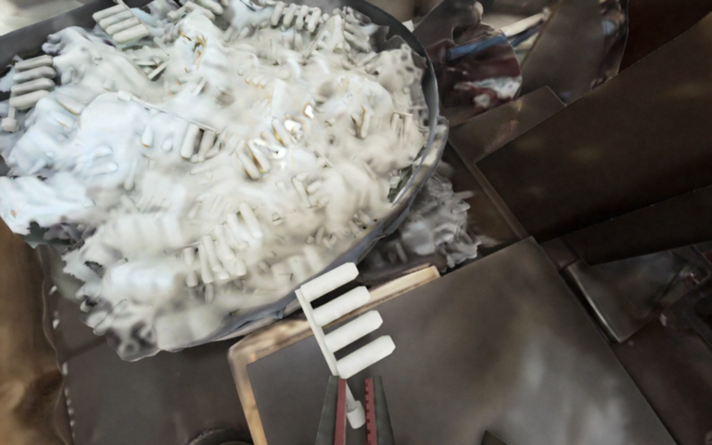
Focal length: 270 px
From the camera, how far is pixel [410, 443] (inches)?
Approx. 8.1 inches.

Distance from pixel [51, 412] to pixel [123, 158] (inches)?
Approx. 11.7 inches.

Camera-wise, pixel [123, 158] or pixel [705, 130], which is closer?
Pixel [705, 130].

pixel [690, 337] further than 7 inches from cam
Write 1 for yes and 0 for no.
1

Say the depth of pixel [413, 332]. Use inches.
Approx. 9.3 inches.

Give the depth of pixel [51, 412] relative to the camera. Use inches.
Approx. 11.2 inches.

